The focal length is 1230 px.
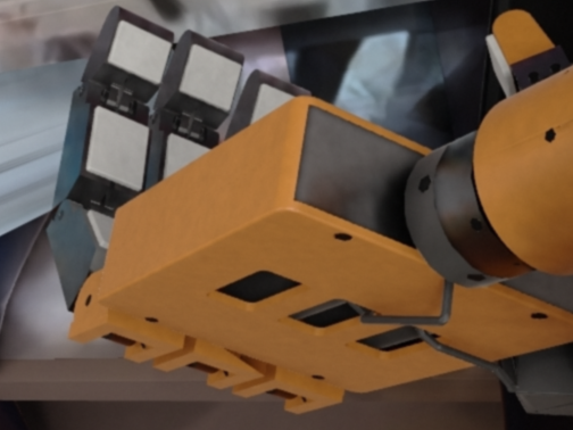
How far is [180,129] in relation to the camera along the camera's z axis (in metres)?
0.561

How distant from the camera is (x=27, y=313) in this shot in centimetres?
139.8

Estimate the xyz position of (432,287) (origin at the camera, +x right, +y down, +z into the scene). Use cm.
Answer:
(4.3, 2.1, 36.7)

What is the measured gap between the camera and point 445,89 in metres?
0.826

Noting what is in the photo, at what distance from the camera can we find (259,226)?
34.5cm

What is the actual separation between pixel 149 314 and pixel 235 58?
0.179 meters

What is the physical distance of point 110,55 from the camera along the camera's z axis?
0.532m

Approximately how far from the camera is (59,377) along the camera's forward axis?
132.6 cm

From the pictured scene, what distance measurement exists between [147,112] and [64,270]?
0.099m

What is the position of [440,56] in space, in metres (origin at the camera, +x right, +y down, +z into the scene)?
(0.099, -0.102, 0.810)

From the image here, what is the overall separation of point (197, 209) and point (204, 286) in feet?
0.099

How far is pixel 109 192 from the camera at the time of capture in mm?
516

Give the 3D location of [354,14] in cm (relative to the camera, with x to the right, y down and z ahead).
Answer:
(4.3, -12.8, 79.6)

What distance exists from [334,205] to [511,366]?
114mm

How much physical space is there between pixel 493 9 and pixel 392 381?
0.954 feet

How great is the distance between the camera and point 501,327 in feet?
1.277

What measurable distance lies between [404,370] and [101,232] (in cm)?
12.6

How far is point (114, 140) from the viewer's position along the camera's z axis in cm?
52.1
